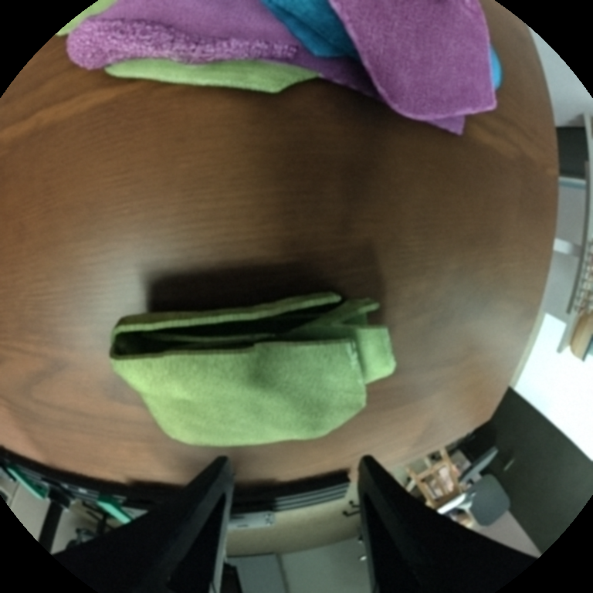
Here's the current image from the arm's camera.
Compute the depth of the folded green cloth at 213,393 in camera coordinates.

Estimated at 11.9 centimeters.

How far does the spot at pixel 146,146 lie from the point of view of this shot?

Around 10.6 centimeters.

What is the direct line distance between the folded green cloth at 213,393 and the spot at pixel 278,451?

~14.8 centimeters

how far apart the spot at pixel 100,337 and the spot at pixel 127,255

I get 6.9 centimeters.

